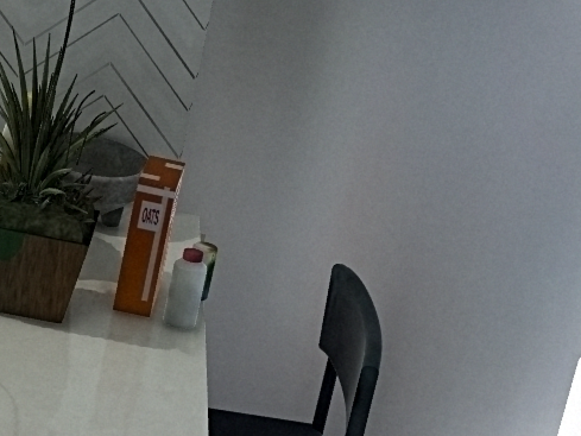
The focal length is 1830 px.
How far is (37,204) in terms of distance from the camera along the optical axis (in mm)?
2634

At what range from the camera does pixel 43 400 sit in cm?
241.6

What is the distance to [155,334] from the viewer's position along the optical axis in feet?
8.912

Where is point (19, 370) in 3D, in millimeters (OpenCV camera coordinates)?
(-367, 206, 2494)

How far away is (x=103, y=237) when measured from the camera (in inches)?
121.24

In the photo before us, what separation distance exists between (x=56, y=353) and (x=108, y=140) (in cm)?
72.7

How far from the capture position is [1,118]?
10.560 ft

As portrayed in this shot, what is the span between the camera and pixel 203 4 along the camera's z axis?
317.4 cm

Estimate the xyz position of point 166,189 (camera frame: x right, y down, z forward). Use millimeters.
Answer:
(-182, -42, 2712)

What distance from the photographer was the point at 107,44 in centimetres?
318.8

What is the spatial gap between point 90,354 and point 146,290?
19.7 centimetres

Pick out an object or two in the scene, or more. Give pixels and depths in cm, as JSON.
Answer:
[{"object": "potted plant", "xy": [29, 250], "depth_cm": 262.5}, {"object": "orange carton", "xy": [166, 181], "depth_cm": 273.8}]

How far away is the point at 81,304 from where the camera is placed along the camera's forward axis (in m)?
2.768

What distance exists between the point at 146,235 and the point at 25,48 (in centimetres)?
60.1
